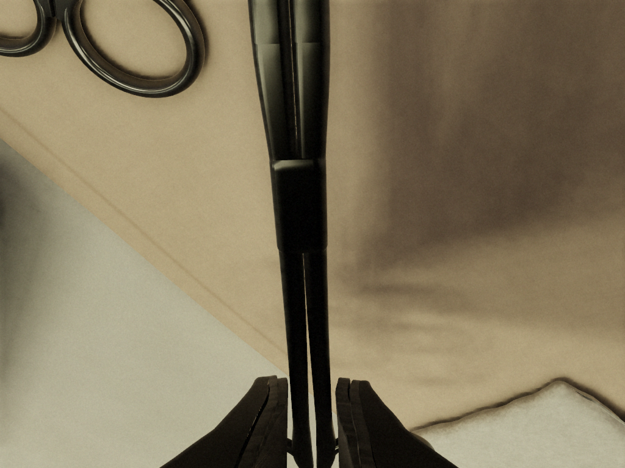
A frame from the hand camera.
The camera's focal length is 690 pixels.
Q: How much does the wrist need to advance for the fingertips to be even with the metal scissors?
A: 29 millimetres
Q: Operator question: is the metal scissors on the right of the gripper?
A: No
